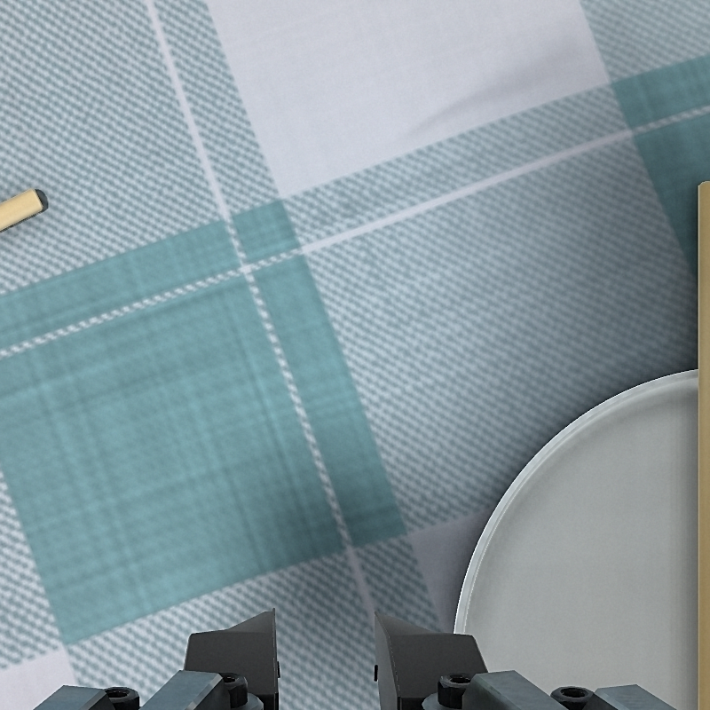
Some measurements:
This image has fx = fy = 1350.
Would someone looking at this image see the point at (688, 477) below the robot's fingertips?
No.
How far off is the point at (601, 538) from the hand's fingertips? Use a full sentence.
The gap from the gripper tips to the point at (601, 538) is around 7.4cm.
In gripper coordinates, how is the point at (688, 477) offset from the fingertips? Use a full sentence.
To touch the point at (688, 477), the robot must shift its gripper 7.7cm right, 1.6cm up and 5.1cm forward.
